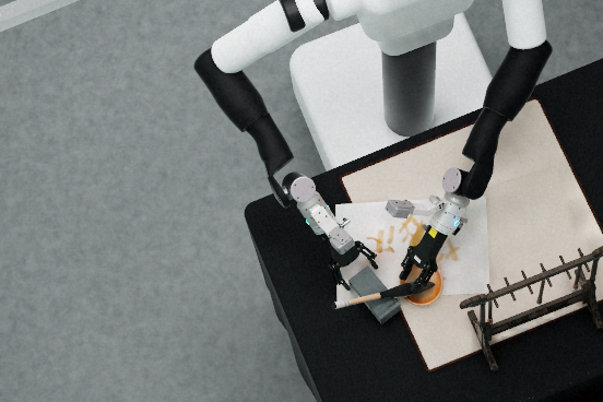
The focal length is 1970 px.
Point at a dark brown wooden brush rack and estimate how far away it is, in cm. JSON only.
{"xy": [588, 290], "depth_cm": 429.2}
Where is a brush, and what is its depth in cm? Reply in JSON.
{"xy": [401, 290], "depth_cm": 440.0}
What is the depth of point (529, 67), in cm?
429.2
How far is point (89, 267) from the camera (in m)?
5.342
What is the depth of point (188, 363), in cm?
523.1
